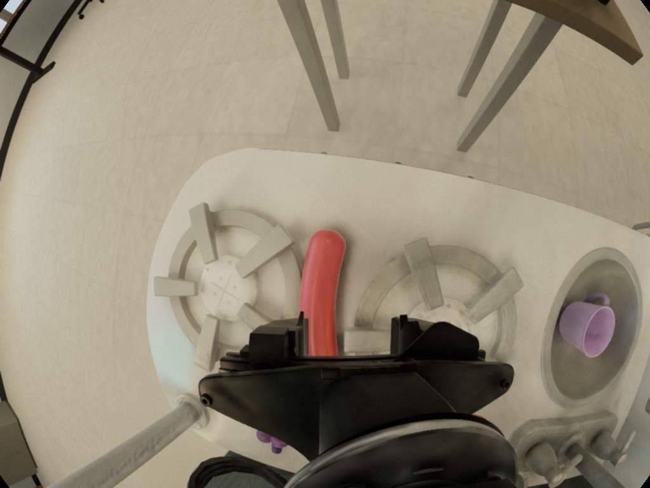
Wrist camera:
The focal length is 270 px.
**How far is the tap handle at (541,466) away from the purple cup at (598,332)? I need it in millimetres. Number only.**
153

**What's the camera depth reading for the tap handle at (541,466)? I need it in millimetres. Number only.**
123

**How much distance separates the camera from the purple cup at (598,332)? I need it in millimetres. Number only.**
177

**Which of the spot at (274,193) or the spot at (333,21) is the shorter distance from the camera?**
spot at (274,193)

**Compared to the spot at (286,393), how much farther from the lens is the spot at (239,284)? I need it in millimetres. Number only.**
136

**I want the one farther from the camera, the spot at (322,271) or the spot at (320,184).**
spot at (320,184)

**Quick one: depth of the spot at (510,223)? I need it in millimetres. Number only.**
184

